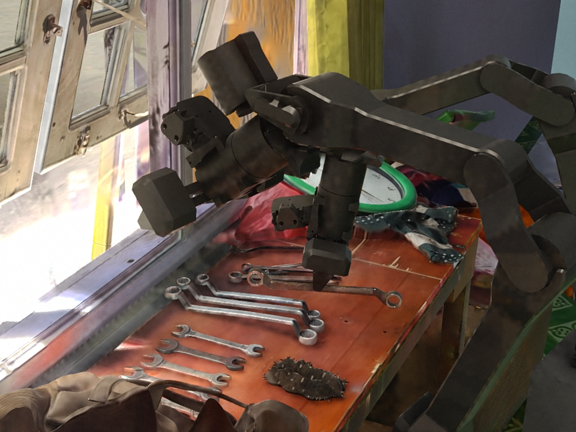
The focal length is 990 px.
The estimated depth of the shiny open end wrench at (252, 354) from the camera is 1.3 m.
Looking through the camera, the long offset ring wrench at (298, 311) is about 1.4 m away.
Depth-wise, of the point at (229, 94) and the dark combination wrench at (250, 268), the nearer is the point at (229, 94).
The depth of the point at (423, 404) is 1.0 m.
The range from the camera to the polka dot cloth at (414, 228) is 1.7 m.
